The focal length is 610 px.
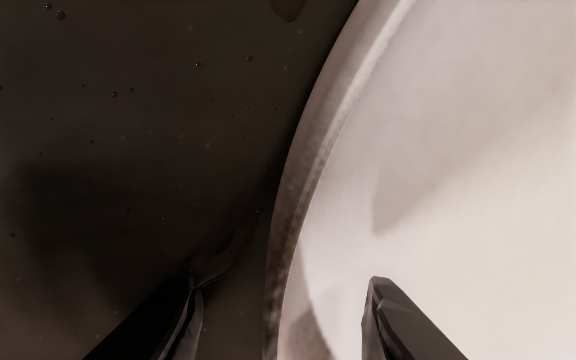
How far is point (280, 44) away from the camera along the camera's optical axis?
0.284 feet

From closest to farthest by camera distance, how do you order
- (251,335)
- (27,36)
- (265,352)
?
(27,36)
(265,352)
(251,335)

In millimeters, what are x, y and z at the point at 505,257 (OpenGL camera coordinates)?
(49, -17, -136)

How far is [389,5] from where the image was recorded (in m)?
0.07

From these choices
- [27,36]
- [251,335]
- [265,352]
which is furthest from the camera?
[251,335]

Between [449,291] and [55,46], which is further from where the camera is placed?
[449,291]

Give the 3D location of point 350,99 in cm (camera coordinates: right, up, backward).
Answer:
(0.7, 0.9, -7.1)

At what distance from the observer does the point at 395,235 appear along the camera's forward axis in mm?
117

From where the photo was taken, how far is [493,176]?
0.12 m

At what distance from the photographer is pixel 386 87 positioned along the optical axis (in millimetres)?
98

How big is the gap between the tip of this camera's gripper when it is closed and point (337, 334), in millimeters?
28

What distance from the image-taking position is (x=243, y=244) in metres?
0.10

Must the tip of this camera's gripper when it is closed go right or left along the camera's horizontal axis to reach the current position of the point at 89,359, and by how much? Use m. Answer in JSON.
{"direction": "left", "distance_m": 0.022}

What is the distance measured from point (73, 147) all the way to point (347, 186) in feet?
0.15

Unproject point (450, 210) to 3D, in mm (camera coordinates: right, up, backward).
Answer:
(32, -6, -120)

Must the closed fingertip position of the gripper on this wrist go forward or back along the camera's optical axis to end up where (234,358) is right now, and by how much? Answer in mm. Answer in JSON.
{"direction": "forward", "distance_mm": 20}

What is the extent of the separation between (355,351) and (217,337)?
1.28 inches

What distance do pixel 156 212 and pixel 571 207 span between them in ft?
0.31

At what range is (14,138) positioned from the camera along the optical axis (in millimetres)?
74

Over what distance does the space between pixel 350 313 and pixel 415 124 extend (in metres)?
0.04

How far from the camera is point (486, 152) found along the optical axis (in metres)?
0.12

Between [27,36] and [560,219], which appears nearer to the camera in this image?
[27,36]

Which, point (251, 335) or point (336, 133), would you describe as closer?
point (336, 133)

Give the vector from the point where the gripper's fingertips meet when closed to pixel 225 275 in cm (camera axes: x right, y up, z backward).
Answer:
(-1.0, 0.4, -0.5)

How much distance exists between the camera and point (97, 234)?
8.8 cm

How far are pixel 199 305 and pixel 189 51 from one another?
0.04 m

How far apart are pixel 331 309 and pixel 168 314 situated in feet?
0.15
